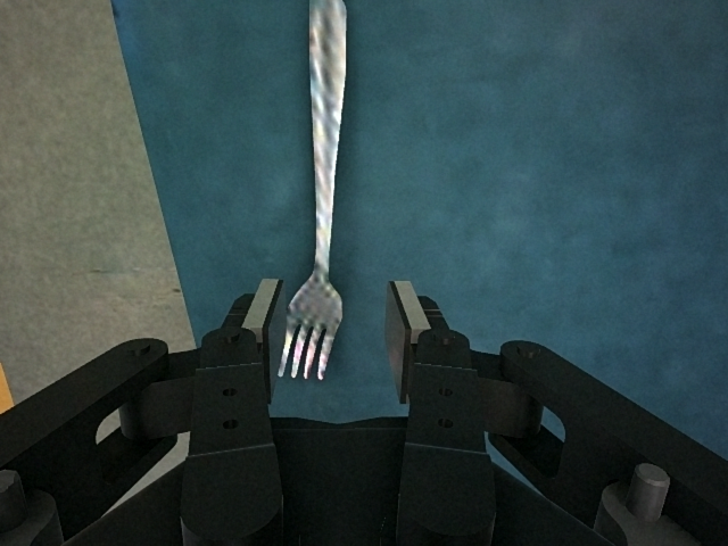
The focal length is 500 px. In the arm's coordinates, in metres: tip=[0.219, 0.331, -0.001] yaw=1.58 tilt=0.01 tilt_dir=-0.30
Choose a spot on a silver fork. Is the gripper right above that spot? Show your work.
Silver fork: at (329, 25)
Going straight down, the gripper lands at: (336, 239)
Error right in the picture ≈ -0.004 m
Error up in the picture ≈ 0.090 m
Picture right, in the arm's axes = (cos(yaw), sin(yaw)) = (cos(1.58), sin(1.58)) = (-0.009, 1.000)
Picture up, in the arm's axes = (-sin(yaw), cos(yaw)) = (-1.000, -0.009)
Move = error right × picture right + error up × picture up = -0.004 × (-0.009, 1.000) + 0.090 × (-1.000, -0.009) = (-0.090, -0.005) m
New position = tip + move = (0.219, 0.331) + (-0.090, -0.005) = (0.129, 0.326) m
Length of the move = √((-0.090)² + (-0.005)²) = 0.090 m
Lined up (within 0.02 m)? 0.090 ≥ 0.02, so no
